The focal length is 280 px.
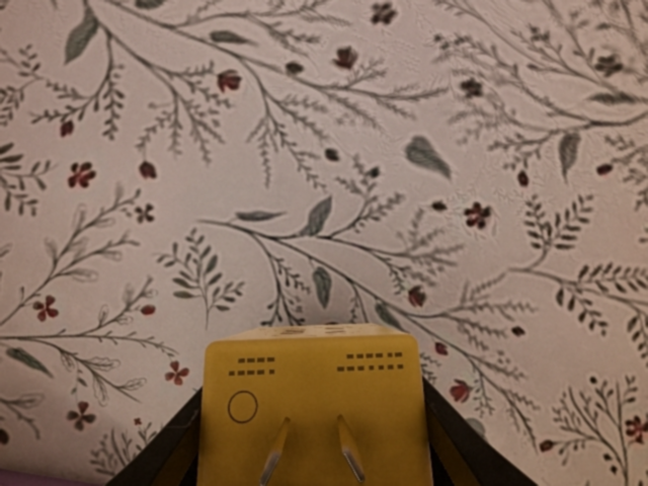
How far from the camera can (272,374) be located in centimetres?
7.3

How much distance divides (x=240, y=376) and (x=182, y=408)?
0.017 meters

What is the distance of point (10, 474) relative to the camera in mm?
143

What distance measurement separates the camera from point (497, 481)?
5.1 cm

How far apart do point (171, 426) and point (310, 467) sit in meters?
0.035

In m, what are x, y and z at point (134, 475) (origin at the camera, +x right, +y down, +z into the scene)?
(-0.037, 0.045, 0.054)

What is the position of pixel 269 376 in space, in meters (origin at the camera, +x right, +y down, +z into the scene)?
(-0.014, 0.035, 0.073)

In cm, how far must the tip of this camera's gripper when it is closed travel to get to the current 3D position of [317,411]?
2.4

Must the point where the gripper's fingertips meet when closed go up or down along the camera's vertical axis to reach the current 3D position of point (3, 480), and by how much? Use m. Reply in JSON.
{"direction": "down", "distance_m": 0.072}

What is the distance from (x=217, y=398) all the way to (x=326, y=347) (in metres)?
0.031

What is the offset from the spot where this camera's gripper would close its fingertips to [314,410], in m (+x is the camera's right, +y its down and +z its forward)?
(0.001, -0.004, -0.023)

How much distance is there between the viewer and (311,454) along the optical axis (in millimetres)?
69

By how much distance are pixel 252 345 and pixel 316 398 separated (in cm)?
2.1

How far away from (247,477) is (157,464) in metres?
0.023

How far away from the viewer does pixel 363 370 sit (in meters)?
0.073

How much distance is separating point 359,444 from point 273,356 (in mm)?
30

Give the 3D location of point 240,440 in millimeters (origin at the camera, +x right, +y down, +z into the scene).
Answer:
(-21, 49, 69)

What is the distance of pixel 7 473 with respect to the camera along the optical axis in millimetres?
143

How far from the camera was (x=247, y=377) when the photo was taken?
2.86 inches

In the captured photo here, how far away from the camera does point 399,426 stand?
0.231 feet

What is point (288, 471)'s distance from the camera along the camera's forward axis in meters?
0.068

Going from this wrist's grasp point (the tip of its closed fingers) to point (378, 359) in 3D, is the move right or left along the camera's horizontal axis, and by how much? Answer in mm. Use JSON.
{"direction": "right", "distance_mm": 17}
